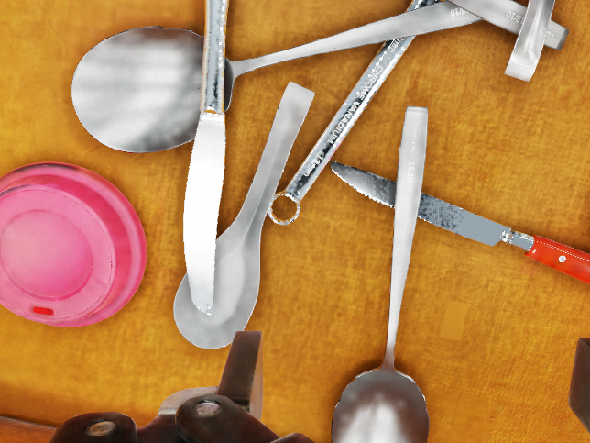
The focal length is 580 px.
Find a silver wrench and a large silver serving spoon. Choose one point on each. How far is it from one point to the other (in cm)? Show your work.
Silver wrench: pixel (316, 158), depth ≈ 32.0 cm
Large silver serving spoon: pixel (155, 114), depth ≈ 31.3 cm
Offset across the image ≈ 9.0 cm
Depth offset = 32.0 - 31.3 = 0.7 cm
Straight-line distance = √(offset across the image² + depth offset²) = √(9.0² + 0.7²) = 9.0 cm
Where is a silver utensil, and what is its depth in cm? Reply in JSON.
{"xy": [393, 442], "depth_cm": 37.8}
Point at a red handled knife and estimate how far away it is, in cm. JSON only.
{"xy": [431, 207], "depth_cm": 33.1}
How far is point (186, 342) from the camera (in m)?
0.36
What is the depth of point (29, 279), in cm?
31.9
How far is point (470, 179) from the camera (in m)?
0.33
